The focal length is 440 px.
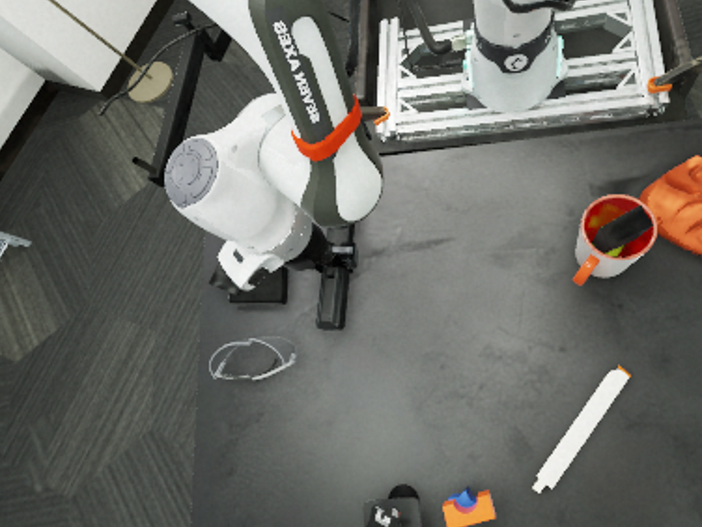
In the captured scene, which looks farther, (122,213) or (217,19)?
(122,213)

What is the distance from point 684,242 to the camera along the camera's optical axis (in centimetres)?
56.9

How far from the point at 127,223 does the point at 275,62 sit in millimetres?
2000

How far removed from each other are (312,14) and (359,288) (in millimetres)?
479

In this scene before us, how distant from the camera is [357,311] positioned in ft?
2.435

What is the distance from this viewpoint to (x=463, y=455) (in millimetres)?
617

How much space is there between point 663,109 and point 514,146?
0.838ft

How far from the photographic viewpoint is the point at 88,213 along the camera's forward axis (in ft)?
7.301

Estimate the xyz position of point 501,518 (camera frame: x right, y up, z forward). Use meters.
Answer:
(0.210, -0.350, 0.577)

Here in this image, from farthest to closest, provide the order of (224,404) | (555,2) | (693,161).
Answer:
(224,404) > (693,161) > (555,2)

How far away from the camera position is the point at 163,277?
1974 mm

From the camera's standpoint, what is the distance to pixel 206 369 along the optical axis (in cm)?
81.5

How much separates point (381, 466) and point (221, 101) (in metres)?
1.971

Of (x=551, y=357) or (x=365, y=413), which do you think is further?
(x=365, y=413)

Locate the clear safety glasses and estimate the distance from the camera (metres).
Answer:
[217,359], 0.787 metres

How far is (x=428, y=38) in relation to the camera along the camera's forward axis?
0.773m

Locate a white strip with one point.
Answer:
(572, 447)

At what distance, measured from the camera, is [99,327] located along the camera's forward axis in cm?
199.8

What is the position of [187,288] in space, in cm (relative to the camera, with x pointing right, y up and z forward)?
(-63.3, -10.1, 191.6)
